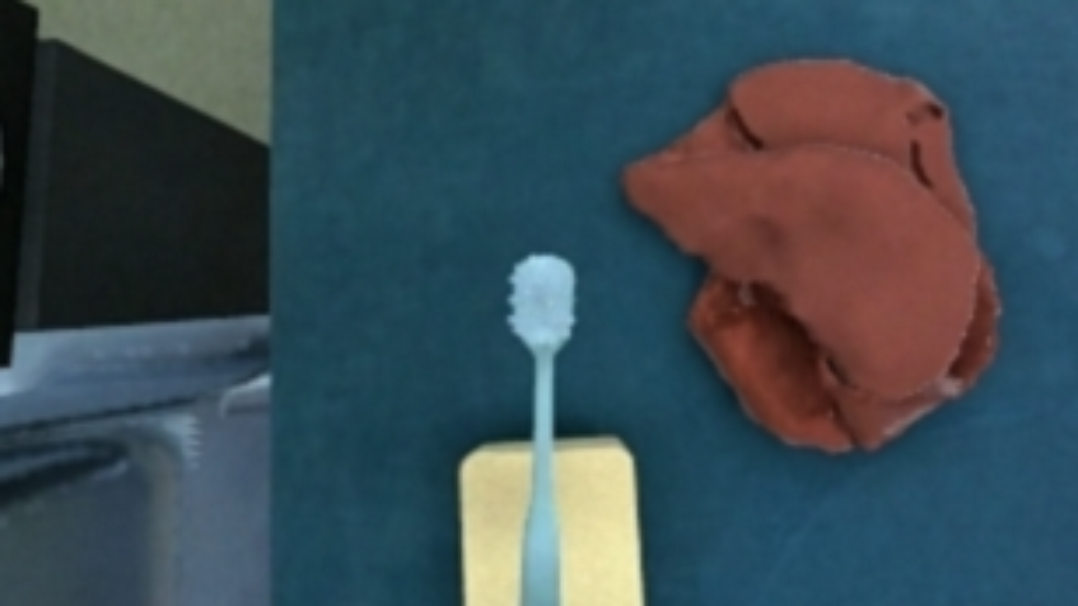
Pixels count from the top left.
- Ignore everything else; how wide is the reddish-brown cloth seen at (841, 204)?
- 14.0 centimetres, roughly.
